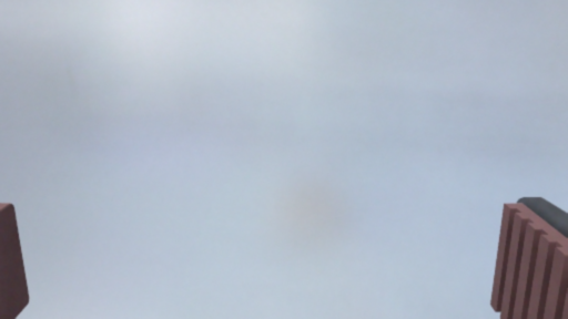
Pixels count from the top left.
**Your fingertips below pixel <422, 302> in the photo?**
No.

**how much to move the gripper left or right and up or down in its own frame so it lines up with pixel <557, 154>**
Go 18.9cm right and 5.0cm down.

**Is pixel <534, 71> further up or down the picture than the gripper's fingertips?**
Pixel <534, 71> is further up in the picture.

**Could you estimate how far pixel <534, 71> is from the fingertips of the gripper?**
34.6cm away.

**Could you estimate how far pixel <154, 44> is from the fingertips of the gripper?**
31.9cm away.

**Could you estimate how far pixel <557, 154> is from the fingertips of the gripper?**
30.1cm away.

